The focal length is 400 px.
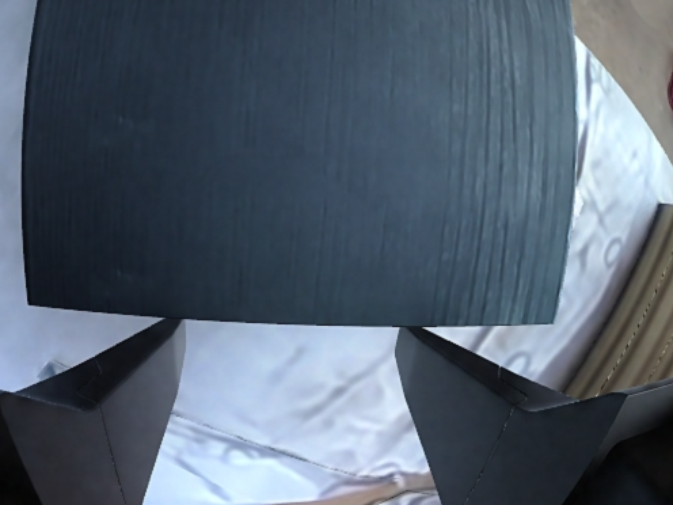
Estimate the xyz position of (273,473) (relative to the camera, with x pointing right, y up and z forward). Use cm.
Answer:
(-3.0, -11.9, 19.5)

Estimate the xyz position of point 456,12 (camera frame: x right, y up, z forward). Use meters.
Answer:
(0.034, 0.063, 0.092)

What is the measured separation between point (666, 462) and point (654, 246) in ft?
0.814

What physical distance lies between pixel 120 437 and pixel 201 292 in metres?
0.043

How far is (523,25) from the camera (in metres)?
0.096

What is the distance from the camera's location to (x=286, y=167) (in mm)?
92

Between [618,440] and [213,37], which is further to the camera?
[213,37]

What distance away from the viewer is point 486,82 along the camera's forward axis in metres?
0.097

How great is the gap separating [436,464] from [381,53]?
0.324 feet

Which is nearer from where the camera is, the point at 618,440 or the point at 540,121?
the point at 618,440

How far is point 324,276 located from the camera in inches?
3.88

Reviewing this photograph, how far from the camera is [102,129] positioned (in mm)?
82

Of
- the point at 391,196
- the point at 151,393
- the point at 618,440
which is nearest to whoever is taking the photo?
the point at 618,440

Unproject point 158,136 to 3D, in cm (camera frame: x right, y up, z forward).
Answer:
(-4.1, 2.8, 8.5)

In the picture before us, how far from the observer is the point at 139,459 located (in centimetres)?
6.7

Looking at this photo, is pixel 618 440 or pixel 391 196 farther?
pixel 391 196

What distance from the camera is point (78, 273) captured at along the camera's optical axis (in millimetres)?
87

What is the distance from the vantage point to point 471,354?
0.294 ft

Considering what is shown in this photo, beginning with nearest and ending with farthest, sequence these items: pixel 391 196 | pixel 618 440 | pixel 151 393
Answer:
pixel 618 440 < pixel 151 393 < pixel 391 196

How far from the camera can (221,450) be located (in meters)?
0.188

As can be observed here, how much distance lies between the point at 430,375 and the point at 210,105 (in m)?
0.082

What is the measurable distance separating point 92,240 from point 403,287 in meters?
0.079

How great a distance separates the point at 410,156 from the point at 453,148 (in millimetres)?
12
